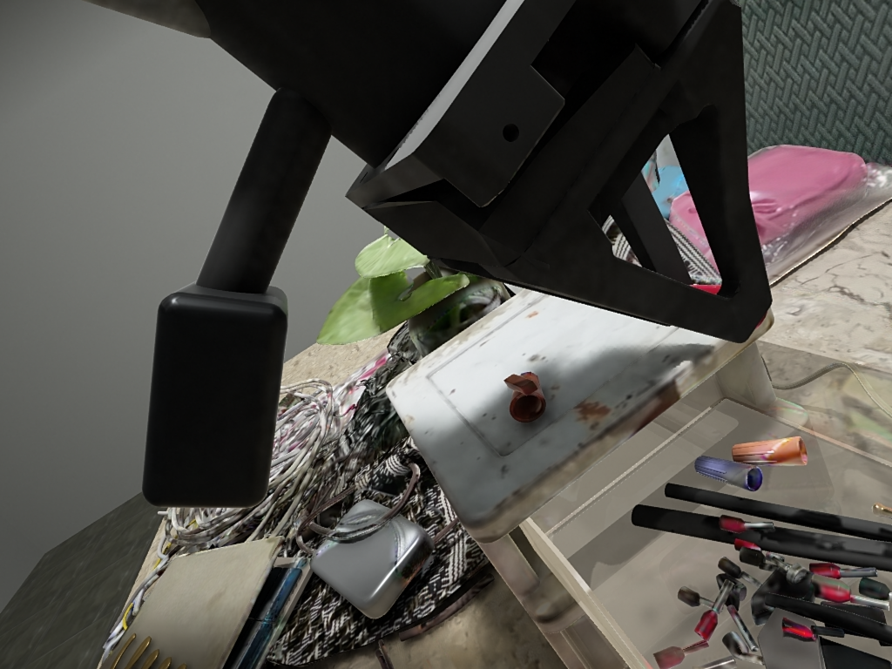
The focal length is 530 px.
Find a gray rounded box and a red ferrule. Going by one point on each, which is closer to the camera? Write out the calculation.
Gray rounded box: at (362, 573), depth ≈ 34.9 cm
Red ferrule: at (711, 622), depth ≈ 14.4 cm
Comparison: 14.4 < 34.9
Answer: red ferrule
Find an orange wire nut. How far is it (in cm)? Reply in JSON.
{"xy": [773, 457], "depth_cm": 17.6}
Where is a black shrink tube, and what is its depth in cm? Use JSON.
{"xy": [860, 547], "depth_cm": 13.9}
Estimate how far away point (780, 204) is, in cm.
45.2
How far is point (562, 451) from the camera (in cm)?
16.6
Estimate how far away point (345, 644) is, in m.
0.345
